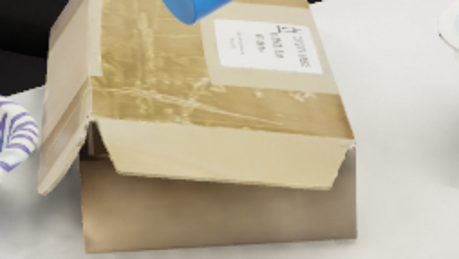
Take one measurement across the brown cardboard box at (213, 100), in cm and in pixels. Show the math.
Physical span ≈ 14.8 cm
Endpoints: (43, 104), (341, 98)
Apparent span = √((341 - 43)² + (104 - 98)²) = 298 px
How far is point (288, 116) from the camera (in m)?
0.832
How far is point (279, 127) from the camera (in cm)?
81.8
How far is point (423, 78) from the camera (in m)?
1.022
